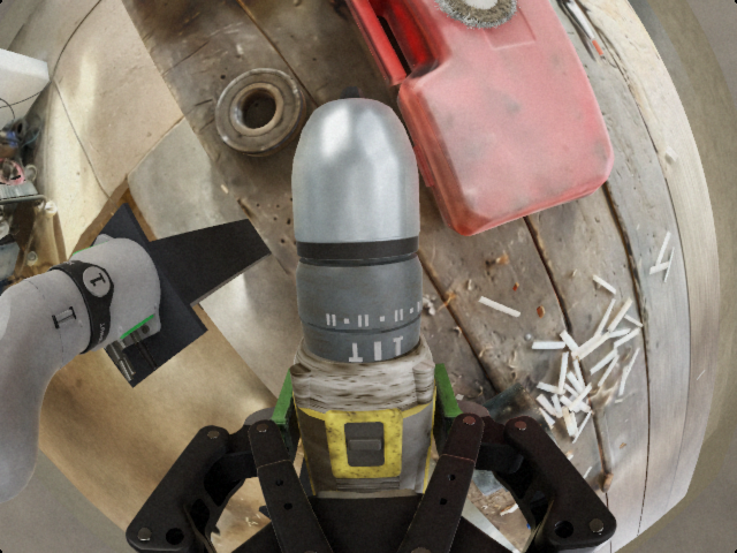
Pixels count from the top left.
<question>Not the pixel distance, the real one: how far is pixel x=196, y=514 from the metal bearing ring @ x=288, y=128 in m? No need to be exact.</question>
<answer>0.36</answer>
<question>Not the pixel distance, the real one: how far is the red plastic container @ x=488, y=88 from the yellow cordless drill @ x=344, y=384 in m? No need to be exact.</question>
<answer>0.31</answer>
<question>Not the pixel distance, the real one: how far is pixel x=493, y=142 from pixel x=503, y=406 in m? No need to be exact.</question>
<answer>0.33</answer>
